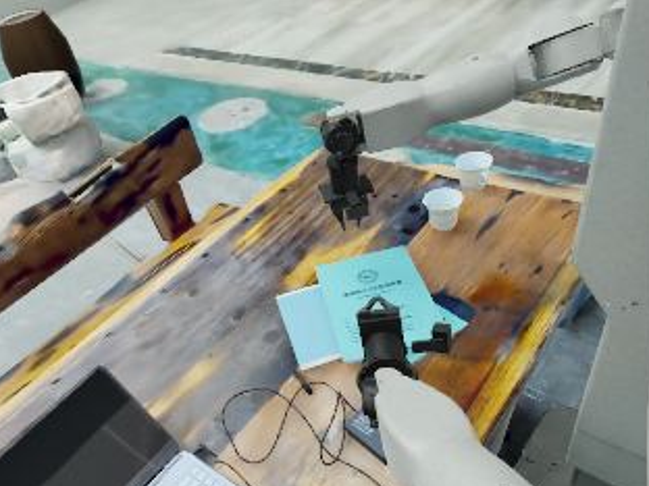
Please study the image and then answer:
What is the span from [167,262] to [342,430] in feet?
3.788

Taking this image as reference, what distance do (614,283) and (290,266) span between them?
73.7cm

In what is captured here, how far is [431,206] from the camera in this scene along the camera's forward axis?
1344mm

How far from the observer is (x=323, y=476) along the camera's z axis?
2.864ft

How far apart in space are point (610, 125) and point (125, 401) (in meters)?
0.817

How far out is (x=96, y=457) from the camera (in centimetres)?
86.2

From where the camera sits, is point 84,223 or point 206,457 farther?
point 84,223

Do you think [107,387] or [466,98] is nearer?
[107,387]

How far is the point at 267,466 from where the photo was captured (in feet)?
2.958

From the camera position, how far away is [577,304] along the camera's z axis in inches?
46.62

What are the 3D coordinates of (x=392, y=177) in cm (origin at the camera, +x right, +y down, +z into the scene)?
(17.8, -17.5, 155.3)

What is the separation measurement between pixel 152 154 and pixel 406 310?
1155 millimetres

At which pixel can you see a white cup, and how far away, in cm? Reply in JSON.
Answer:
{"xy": [475, 175], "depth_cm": 140.2}

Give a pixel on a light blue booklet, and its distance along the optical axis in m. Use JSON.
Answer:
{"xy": [306, 327], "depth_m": 1.132}

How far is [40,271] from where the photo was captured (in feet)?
5.309

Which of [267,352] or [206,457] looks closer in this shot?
[206,457]

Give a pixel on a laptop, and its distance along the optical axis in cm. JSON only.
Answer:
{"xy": [82, 455], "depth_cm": 85.2}

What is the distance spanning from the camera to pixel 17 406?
3.577ft

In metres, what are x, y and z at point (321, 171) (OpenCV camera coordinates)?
(-0.016, -0.200, 1.601)

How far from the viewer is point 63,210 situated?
1646 mm
